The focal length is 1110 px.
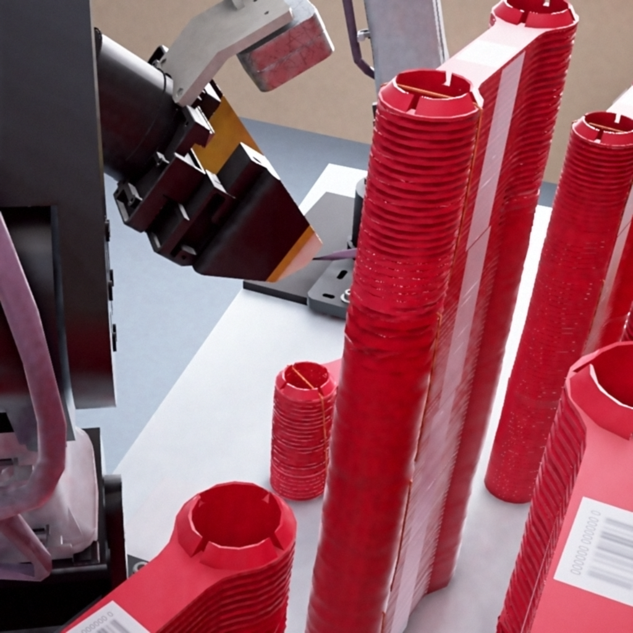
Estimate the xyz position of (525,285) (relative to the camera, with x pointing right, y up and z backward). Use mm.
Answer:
(176, 26, -936)

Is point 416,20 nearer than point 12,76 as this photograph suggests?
No

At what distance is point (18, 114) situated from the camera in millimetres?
248

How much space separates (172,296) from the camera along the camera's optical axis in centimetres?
224.2

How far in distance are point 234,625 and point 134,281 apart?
1985 mm

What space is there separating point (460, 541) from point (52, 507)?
0.992 feet

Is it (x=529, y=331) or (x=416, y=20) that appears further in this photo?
(x=416, y=20)

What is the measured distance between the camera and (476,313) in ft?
1.730

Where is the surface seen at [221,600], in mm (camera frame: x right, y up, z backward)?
(-28, -84, -328)

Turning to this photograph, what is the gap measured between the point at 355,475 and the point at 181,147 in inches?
6.69

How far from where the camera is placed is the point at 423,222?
406 mm

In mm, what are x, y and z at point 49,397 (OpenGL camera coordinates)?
(-61, -19, -252)

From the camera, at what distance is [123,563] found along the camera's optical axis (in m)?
0.509

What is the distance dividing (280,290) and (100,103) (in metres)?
0.407

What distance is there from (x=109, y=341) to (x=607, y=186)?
1.304 ft

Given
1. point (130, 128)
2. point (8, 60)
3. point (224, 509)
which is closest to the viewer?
point (8, 60)

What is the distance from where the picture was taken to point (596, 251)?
0.612 meters

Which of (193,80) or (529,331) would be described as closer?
(193,80)

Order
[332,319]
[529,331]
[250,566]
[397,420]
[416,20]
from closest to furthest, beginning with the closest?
1. [250,566]
2. [397,420]
3. [529,331]
4. [416,20]
5. [332,319]

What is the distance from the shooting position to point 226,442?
2.463ft

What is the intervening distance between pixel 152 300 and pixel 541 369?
1640mm

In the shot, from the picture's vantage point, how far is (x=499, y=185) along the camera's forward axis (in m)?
0.487

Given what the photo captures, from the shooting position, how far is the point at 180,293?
225.1cm
